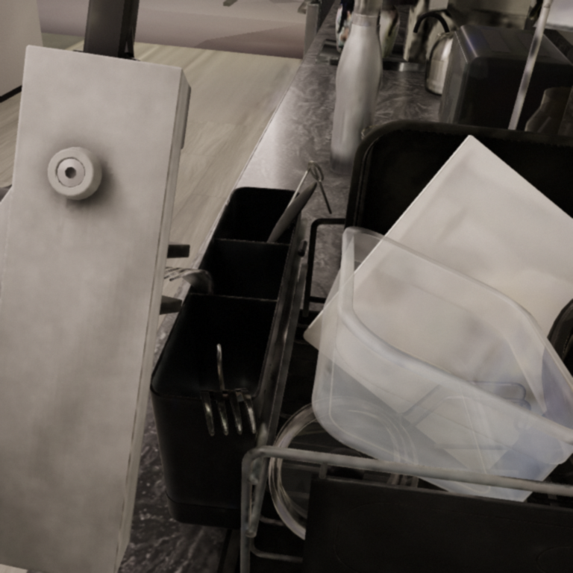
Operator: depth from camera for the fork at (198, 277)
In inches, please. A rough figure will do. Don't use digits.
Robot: Fifteen inches.
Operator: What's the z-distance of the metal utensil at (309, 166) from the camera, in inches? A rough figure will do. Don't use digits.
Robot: Twenty inches.
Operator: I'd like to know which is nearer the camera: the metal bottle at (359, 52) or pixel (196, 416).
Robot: Pixel (196, 416).
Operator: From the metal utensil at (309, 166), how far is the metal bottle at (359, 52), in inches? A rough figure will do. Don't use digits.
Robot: Seventeen inches.
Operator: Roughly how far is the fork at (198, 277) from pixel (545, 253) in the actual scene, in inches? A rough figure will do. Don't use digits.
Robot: Nine inches.
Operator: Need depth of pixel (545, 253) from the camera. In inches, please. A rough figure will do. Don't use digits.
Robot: Seventeen inches.
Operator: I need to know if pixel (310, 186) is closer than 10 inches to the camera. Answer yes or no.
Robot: No.
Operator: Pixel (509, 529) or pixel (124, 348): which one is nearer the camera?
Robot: Pixel (124, 348).
